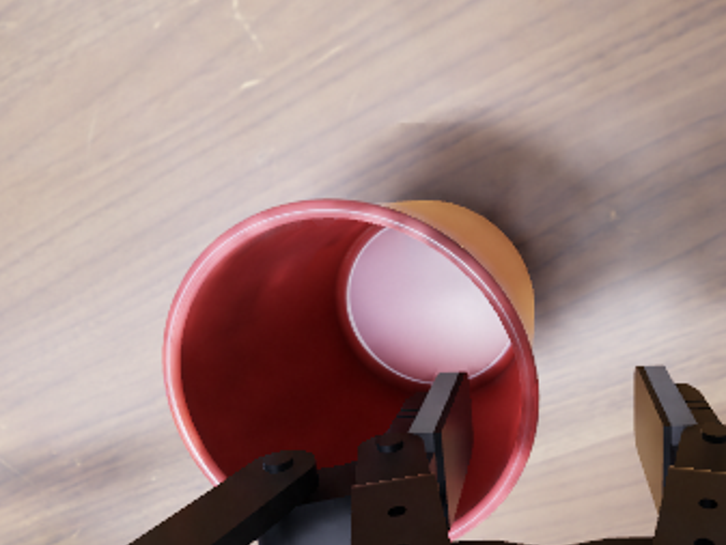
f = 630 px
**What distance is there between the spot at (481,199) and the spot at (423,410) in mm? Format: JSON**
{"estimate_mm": 107}

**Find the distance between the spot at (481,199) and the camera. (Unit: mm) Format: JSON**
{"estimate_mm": 219}

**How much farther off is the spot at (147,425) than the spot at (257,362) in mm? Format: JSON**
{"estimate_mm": 91}

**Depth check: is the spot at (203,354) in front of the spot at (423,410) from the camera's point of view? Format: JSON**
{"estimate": false}

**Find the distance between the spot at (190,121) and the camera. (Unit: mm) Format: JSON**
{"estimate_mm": 251}

